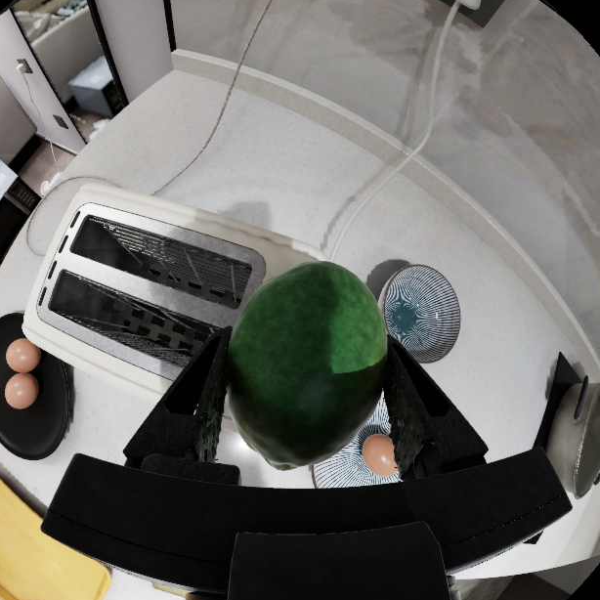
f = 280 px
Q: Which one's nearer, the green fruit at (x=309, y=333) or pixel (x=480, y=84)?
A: The green fruit at (x=309, y=333).
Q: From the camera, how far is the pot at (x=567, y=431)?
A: 33.9cm.
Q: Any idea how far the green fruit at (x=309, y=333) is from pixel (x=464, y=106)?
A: 37.7cm.
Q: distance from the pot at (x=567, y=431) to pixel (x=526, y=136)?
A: 53.5cm.
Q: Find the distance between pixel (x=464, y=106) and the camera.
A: 25.8cm.
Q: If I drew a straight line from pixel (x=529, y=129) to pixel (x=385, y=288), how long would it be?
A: 29.1cm.
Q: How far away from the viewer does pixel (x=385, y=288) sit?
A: 29.6cm.
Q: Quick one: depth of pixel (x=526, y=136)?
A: 23.5cm.
